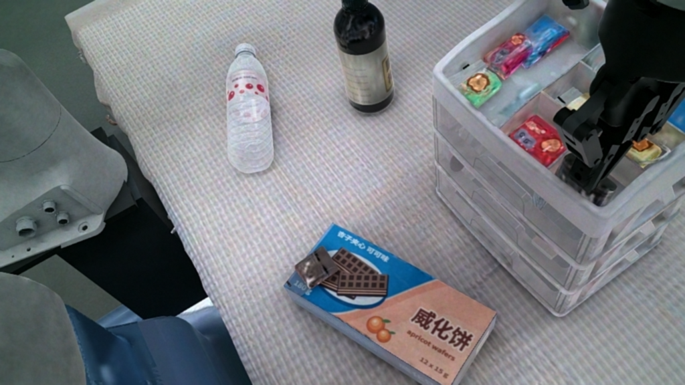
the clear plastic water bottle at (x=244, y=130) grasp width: 5.9 cm
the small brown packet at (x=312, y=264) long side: 6.1 cm
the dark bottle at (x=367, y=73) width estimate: 6.4 cm
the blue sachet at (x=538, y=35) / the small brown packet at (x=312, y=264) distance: 33.5 cm
